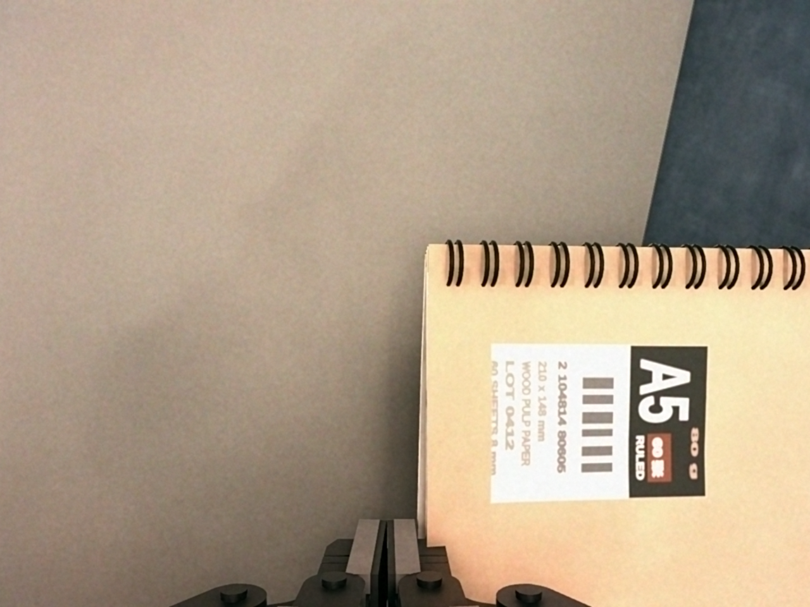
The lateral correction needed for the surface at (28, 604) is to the left.
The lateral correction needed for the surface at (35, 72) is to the left.
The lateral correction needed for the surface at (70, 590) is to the left.
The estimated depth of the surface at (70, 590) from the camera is 225mm.
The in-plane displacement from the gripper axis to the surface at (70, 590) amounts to 91mm to the left and 21mm down.
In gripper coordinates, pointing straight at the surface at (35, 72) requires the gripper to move up.
